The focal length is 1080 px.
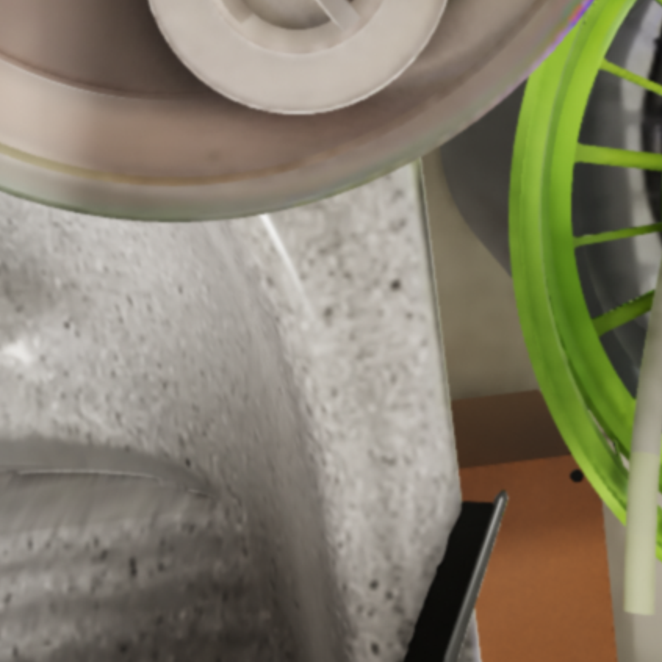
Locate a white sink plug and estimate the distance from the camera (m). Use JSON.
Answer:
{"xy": [293, 17], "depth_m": 0.127}

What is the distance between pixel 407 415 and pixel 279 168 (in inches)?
6.74

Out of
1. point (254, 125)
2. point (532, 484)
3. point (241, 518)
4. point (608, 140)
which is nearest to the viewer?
point (254, 125)

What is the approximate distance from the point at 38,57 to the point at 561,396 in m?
0.41

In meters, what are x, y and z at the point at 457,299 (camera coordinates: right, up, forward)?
(0.142, 0.036, 1.224)

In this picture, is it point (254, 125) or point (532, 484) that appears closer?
point (254, 125)

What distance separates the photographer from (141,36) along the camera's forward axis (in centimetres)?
13.9

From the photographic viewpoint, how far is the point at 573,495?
1010 millimetres

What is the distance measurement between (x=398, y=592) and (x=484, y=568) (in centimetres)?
2.6

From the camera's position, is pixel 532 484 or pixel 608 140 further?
pixel 532 484

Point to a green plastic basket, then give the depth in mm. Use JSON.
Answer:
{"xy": [551, 346], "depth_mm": 514}

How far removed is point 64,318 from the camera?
46.3cm

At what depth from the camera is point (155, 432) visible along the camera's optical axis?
0.46 metres

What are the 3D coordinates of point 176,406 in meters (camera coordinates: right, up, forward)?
(-0.064, -0.030, 0.443)

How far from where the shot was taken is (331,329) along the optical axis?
29.9cm

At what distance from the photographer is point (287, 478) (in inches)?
14.53

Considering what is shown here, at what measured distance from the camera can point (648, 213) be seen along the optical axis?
0.75 metres

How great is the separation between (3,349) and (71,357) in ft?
0.11

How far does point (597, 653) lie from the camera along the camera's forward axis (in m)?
1.05
